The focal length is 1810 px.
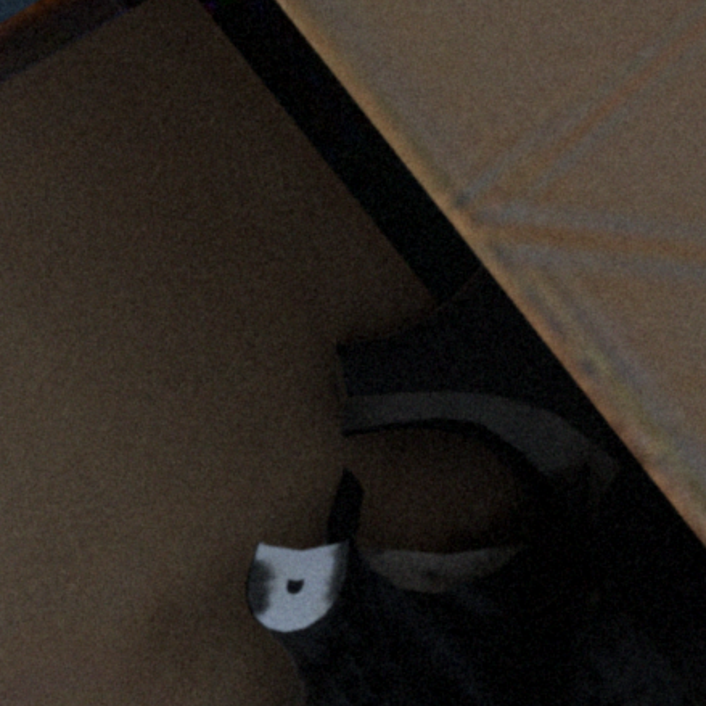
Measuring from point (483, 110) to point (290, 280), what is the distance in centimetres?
13.5

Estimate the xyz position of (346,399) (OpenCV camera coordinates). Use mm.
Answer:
(-1, 8, 303)

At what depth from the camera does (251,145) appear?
0.331 m

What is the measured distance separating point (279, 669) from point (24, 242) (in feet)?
0.274

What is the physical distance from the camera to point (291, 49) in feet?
1.139

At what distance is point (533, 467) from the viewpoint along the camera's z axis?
0.317 metres

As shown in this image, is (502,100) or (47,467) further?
(47,467)

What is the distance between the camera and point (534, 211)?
189 mm

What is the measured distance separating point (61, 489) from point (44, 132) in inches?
2.59

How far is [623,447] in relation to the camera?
284 mm

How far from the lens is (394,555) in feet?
0.963

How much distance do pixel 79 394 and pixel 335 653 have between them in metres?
0.077

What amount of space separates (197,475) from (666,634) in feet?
0.266

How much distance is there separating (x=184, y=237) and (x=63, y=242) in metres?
0.022

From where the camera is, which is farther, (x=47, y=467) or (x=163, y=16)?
(x=163, y=16)

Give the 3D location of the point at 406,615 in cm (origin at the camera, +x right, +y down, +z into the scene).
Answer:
(0.8, 3.7, 25.6)

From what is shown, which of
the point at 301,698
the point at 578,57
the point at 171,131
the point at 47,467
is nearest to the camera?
the point at 578,57

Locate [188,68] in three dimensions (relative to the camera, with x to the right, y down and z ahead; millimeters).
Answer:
(-30, -52, 333)

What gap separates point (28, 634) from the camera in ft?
0.916

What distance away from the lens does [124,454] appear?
29.7cm

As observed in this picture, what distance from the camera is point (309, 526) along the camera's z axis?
0.304 m

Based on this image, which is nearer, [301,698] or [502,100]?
[502,100]

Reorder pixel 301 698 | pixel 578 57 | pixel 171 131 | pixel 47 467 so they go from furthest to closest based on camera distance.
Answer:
pixel 171 131 → pixel 47 467 → pixel 301 698 → pixel 578 57
